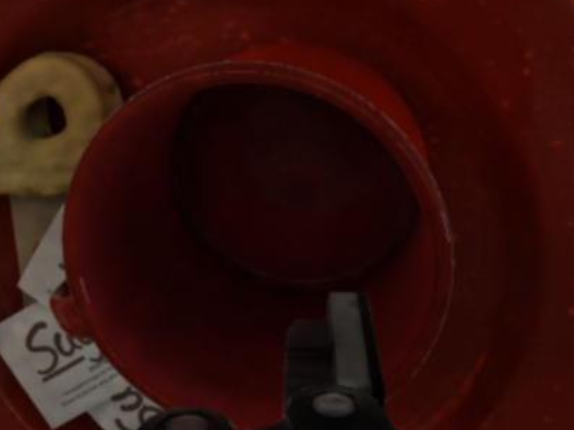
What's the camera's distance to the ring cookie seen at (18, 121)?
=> It's 0.294 m away.
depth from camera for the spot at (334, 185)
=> That's 0.295 m.
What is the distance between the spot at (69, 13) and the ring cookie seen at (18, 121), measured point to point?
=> roughly 0.036 m
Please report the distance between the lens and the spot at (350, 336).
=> Roughly 0.145 m from the viewpoint.
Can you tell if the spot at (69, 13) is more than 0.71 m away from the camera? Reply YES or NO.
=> NO
